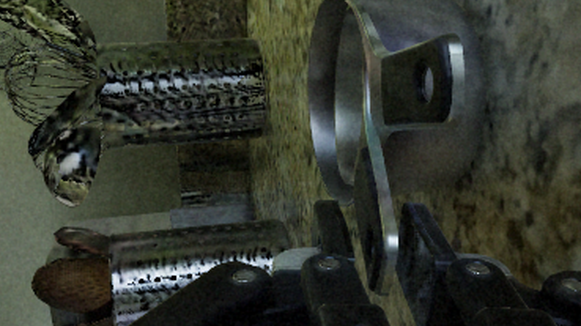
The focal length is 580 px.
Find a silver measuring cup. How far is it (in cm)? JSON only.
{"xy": [375, 205], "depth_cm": 16.8}
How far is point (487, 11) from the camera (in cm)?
20.5
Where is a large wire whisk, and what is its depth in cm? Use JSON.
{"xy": [81, 65], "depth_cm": 65.4}
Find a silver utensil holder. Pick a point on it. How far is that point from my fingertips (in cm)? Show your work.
Where the fingertips would meet: at (366, 232), depth ≈ 17.0 cm
Silver utensil holder: at (140, 128), depth ≈ 63.2 cm
Forward = object depth - fingertip depth = 63.2 - 17.0 = 46.2 cm
Right of the fingertips ≈ -17.4 cm
Down from the fingertips ≈ -9.7 cm
Straight-line distance = √(forward² + right² + down²) = √(46.2² + (-17.4)² + (-9.7)²) = 50.3 cm
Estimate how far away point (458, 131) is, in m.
0.209
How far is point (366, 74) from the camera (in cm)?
20.0
